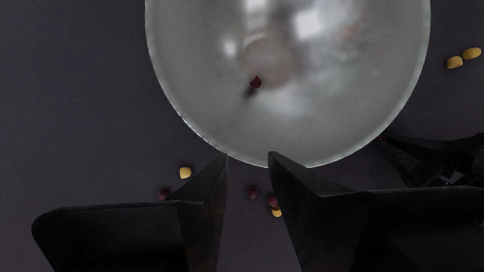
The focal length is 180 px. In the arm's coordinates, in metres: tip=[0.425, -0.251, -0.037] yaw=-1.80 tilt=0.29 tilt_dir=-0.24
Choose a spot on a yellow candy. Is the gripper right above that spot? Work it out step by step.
Yellow candy: pixel (473, 51)
Spot straight below the gripper: (242, 147)
Offset right in the picture: about 0.294 m
Offset up in the picture: about 0.100 m
Picture right, in the arm's axes = (cos(yaw), sin(yaw)) = (cos(-1.80), sin(-1.80)) = (-0.227, -0.974)
Picture up, in the arm's axes = (-sin(yaw), cos(yaw)) = (0.974, -0.227)
Move = offset right * picture right + offset up * picture up = 0.294 * (-0.227, -0.974) + 0.100 * (0.974, -0.227) = (0.031, -0.309) m
Target = tip + move = (0.425, -0.251) + (0.031, -0.309) = (0.456, -0.560) m
Distance to move = sqrt(0.031^2 + (-0.309)^2) = 0.311 m
Lined up (within 0.02 m)? 0.311 >= 0.02, so no
